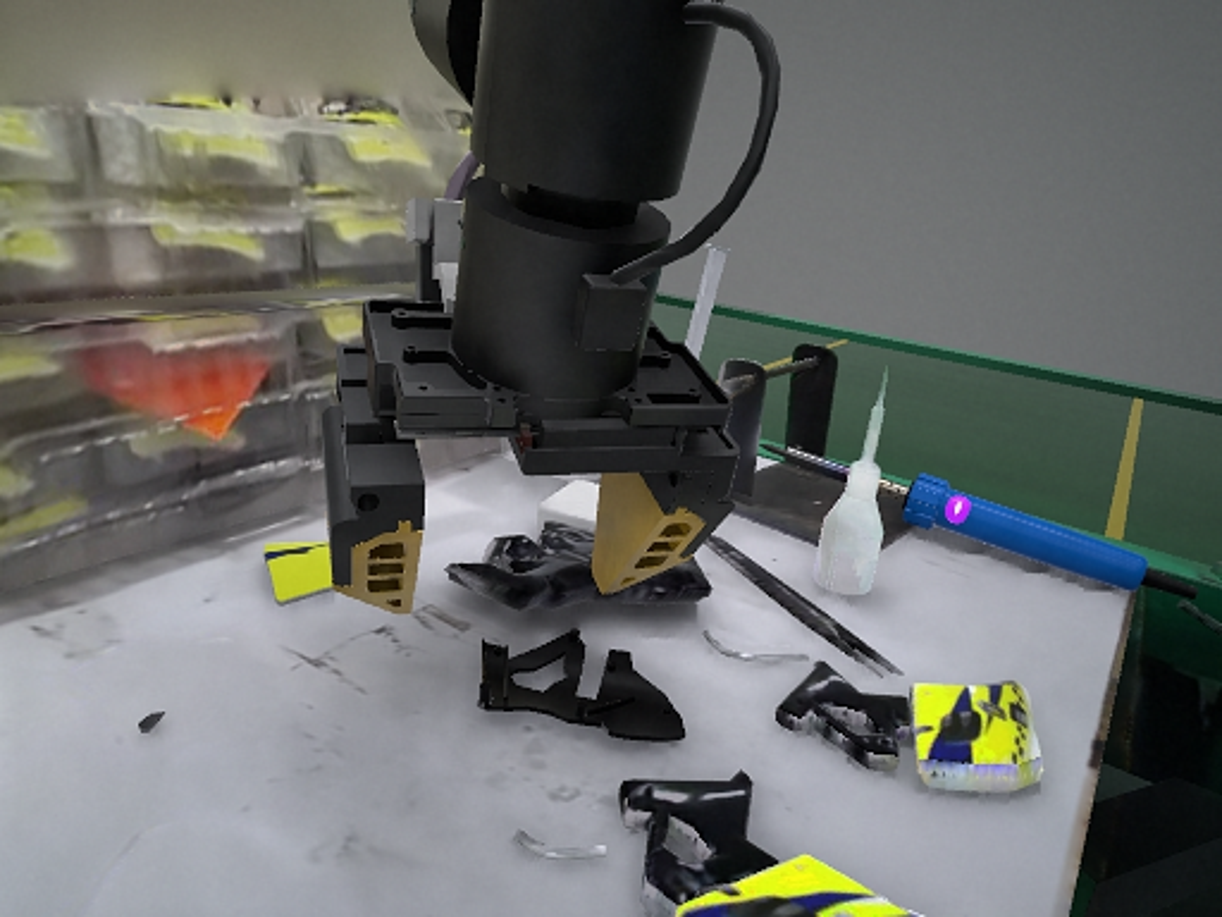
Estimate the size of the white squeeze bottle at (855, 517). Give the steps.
Physical span ≈ 6.1 cm
Endpoints: (838, 594), (866, 470)
Span in the image = √((866 − 838)² + (594 − 470)²) = 127 px
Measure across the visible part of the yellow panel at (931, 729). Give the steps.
Physical span ≈ 8.7 cm
Endpoints: (776, 714), (1038, 740)
Span in the image = √((1038 − 776)² + (740 − 714)²) = 263 px
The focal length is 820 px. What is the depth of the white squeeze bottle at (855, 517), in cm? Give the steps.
Depth = focal length × physical span / span in the image = 820 × 6.1 / 127 = 39.4 cm
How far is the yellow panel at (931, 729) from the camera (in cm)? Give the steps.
Depth = focal length × physical span / span in the image = 820 × 8.7 / 263 = 27.1 cm
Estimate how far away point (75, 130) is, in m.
0.302
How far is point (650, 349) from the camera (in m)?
0.274
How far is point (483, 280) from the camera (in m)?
0.214
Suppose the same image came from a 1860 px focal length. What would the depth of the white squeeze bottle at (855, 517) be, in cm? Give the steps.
Depth = focal length × physical span / span in the image = 1860 × 6.1 / 127 = 89.3 cm
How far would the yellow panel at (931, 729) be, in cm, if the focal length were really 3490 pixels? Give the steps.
Depth = focal length × physical span / span in the image = 3490 × 8.7 / 263 = 115.4 cm
